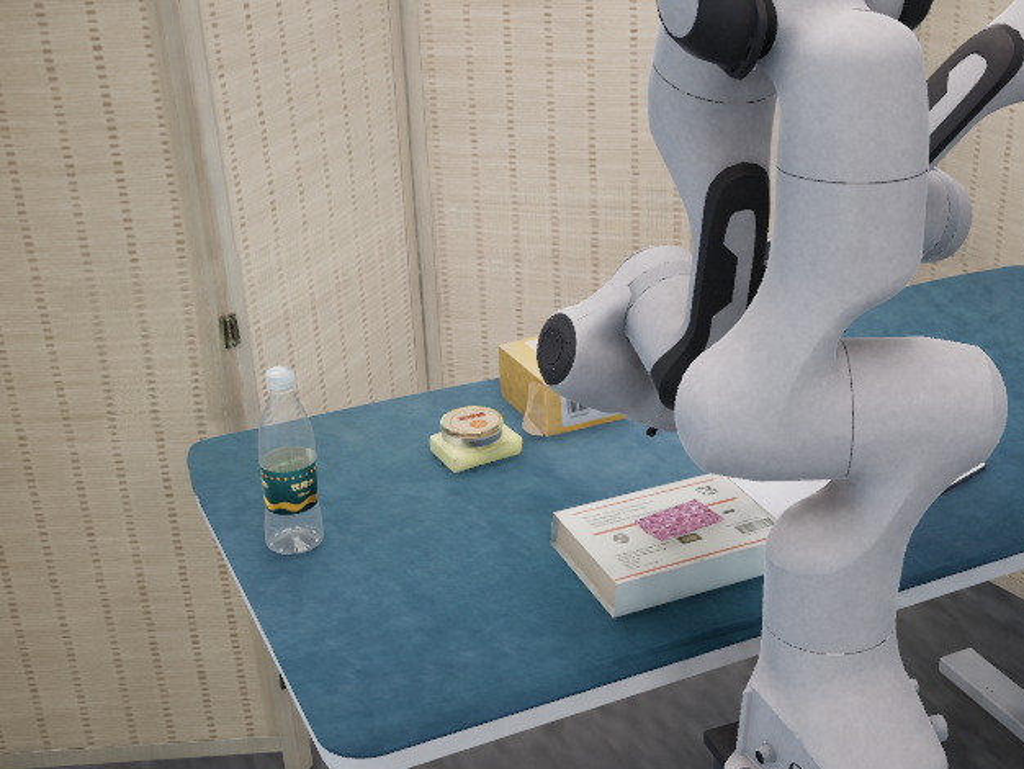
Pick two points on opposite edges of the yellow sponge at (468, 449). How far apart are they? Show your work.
Real size ≈ 10.7 cm
Endpoints: (435, 454), (521, 443)
Size in the image = √((521 - 435)² + (454 - 443)²) = 87 px
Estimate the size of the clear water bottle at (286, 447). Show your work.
Real size ≈ 18.4 cm
Endpoints: (282, 391), (296, 552)
Size in the image = √((296 - 282)² + (552 - 391)²) = 162 px
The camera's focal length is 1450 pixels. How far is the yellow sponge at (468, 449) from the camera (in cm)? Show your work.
Depth = focal length × real size / size in the image = 1450 × 10.7 / 87 = 178.3 cm
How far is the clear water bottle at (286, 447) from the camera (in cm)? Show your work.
Depth = focal length × real size / size in the image = 1450 × 18.4 / 162 = 164.7 cm
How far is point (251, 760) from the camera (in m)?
2.390
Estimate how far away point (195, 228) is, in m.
1.943
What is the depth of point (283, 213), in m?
2.079
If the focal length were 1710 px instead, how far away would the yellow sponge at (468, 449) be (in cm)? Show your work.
Depth = focal length × real size / size in the image = 1710 × 10.7 / 87 = 210.3 cm
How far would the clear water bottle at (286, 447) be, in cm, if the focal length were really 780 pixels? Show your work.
Depth = focal length × real size / size in the image = 780 × 18.4 / 162 = 88.6 cm
